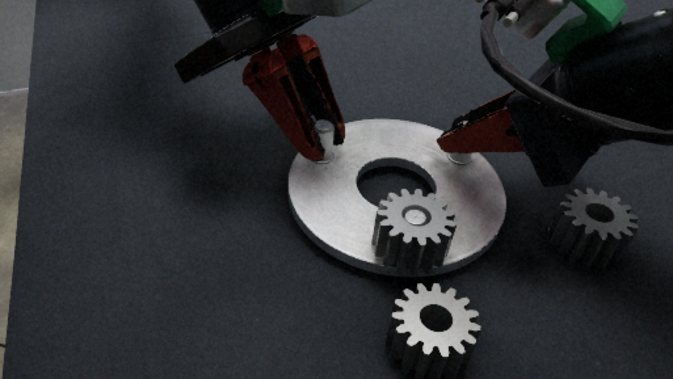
The silver planetary gear at (442, 328) is at a depth of 10.9 inches.
In the depth comparison of the point at (40, 110) and the point at (15, 300), the closer one is the point at (15, 300).
The estimated distance from the point at (97, 92) to the point at (458, 257) is 12.2 inches.
Comparing how far the point at (102, 290) and the point at (500, 238) are from the camera, the farther is the point at (500, 238).
Judging by eye, the point at (458, 257) is 12.3 inches from the camera.
Judging by eye, the point at (64, 302) is 11.4 inches from the camera.
The point at (97, 92) is at a depth of 17.2 inches.
